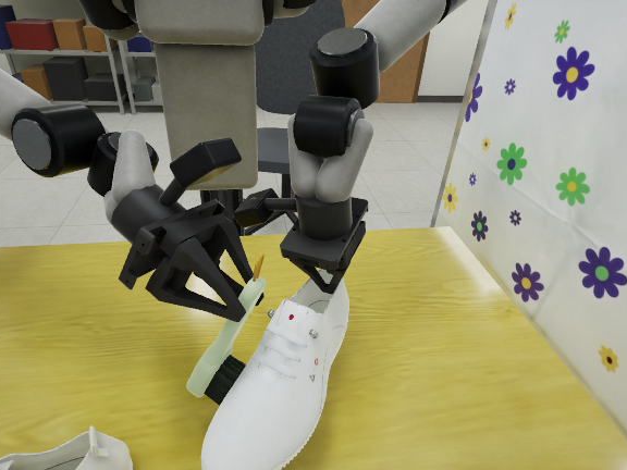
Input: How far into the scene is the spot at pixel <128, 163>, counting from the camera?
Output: 35.9 centimetres.
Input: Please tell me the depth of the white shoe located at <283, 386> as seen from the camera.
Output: 37.0 centimetres.
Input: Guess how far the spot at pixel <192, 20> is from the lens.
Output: 61.0 centimetres.
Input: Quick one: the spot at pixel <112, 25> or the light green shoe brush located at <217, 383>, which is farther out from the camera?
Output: The spot at pixel <112, 25>.
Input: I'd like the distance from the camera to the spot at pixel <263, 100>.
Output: 205.4 centimetres.
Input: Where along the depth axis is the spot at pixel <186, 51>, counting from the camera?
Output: 66.0 centimetres.
